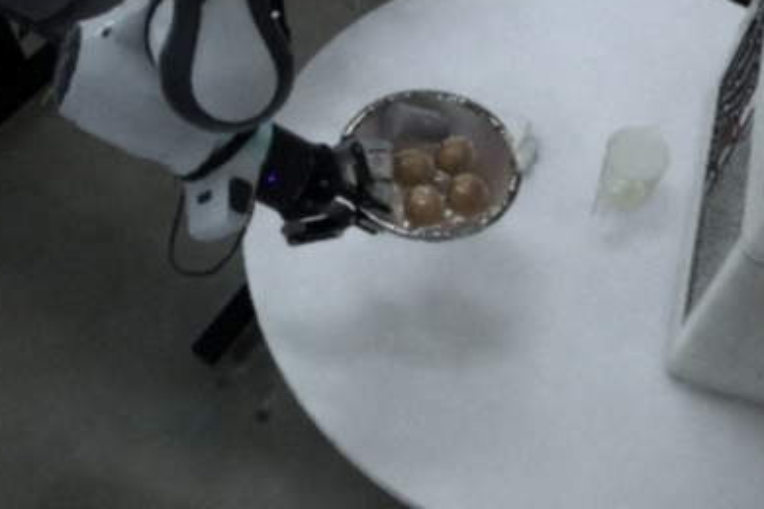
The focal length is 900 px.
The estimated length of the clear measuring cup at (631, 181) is 108 millimeters.
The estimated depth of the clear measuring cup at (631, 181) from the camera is 1100 millimeters.
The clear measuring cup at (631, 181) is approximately 73 millimeters in width.
